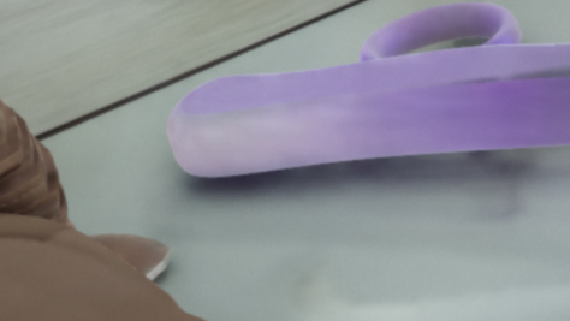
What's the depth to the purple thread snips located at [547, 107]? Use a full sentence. In this image, the depth of the purple thread snips located at [547, 107] is roughly 25.9 centimetres.
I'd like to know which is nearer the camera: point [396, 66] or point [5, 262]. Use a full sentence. Of point [5, 262] and point [396, 66], the one nearer the lens is point [5, 262].
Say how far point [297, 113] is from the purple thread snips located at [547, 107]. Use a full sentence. Measured in 3D, the distance from point [297, 113] to the purple thread snips located at [547, 107] is 4.6 centimetres.
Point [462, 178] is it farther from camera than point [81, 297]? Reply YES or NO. YES
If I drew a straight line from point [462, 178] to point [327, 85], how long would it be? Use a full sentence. The direct distance between point [462, 178] and point [327, 85] works out to 3.0 centimetres.
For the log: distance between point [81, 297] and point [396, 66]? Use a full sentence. Point [81, 297] and point [396, 66] are 10.3 centimetres apart.
